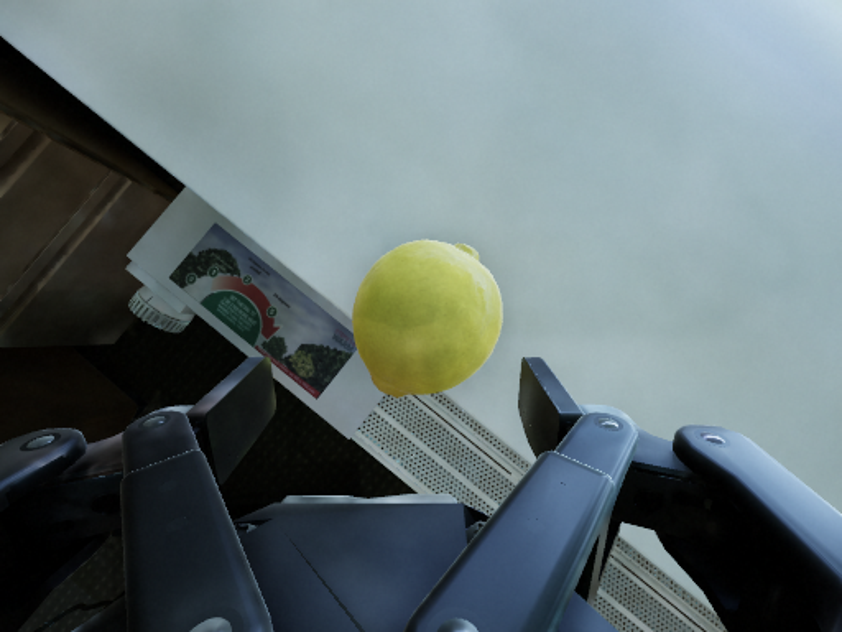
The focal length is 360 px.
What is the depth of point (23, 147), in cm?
49.7
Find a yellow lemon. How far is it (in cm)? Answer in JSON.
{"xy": [428, 313], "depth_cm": 13.6}
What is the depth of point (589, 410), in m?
0.093
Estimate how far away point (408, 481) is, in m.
0.361
